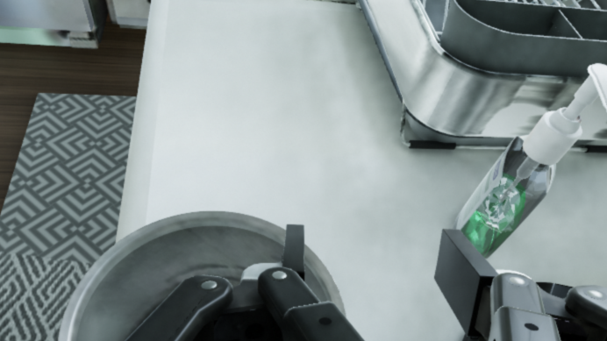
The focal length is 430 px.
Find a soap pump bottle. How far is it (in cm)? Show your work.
Position in the image: (488, 215)
Edges: (516, 135), (555, 169)
Apparent size = √((555 − 516)² + (169 − 135)²) = 52 px
Actual size ≈ 4.0 cm
Depth = focal length × actual size / apparent size = 430 × 4.0 / 52 = 33.1 cm
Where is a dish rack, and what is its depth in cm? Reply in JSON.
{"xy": [492, 87], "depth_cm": 36.5}
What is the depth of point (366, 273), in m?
0.373
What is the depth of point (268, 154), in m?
0.435
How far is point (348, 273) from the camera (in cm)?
37.0
